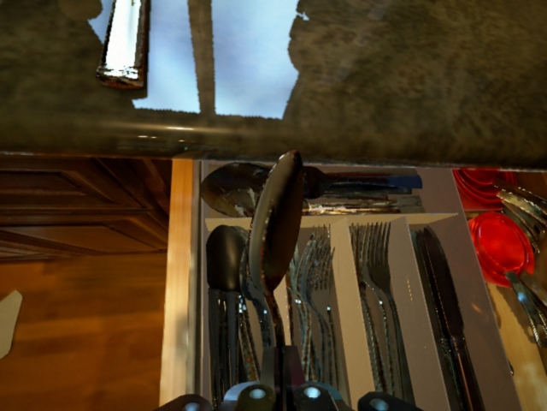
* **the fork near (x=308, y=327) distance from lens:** 9.4 inches.
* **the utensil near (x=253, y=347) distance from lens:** 9.0 inches.
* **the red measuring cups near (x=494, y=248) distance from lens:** 12.1 inches.
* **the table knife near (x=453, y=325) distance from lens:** 10.7 inches.
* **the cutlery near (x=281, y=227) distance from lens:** 5.4 inches.
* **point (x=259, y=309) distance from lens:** 9.3 inches.
